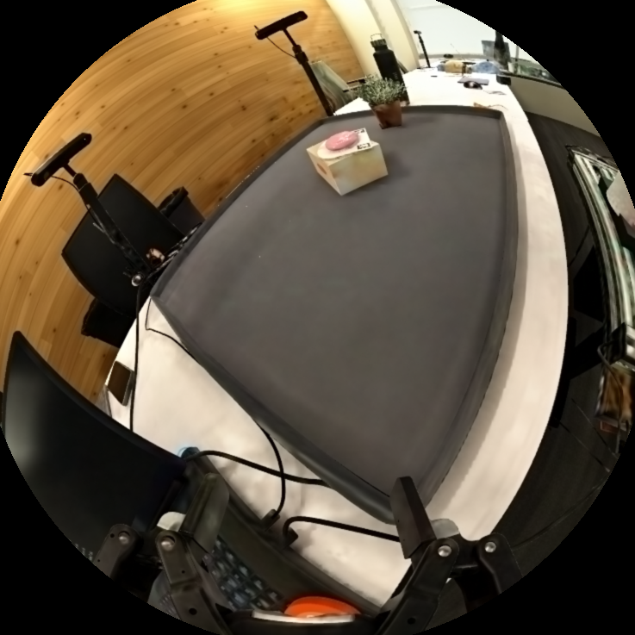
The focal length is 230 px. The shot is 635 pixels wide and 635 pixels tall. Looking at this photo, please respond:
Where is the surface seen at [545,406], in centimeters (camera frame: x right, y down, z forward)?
(18.9, 7.4, 11.4)

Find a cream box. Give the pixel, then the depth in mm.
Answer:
(374, 167), 306 mm

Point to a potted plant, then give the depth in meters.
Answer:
(387, 119), 0.396 meters

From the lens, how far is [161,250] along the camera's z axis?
0.81 m

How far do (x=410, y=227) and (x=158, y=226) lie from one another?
938 mm

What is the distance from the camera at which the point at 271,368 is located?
24.0 centimetres

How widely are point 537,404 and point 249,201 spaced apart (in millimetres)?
605

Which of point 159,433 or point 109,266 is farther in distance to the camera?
point 109,266

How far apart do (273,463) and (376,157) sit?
425 mm

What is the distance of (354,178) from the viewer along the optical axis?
31.6 cm

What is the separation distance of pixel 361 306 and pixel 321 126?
76.0 centimetres

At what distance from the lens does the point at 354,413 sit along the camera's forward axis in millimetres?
184

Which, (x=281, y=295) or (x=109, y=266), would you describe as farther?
(x=109, y=266)

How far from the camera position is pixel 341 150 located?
0.30 metres

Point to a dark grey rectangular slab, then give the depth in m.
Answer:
[399,346], 0.195 m

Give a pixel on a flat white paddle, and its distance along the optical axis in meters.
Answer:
[359,142], 0.293 meters

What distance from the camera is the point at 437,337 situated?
0.603ft

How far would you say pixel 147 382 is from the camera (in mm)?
341

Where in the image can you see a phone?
(124, 381)

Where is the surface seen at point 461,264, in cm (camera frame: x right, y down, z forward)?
(14.9, -5.5, 20.3)

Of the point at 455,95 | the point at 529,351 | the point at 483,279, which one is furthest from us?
the point at 455,95

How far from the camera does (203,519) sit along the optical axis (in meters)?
0.06
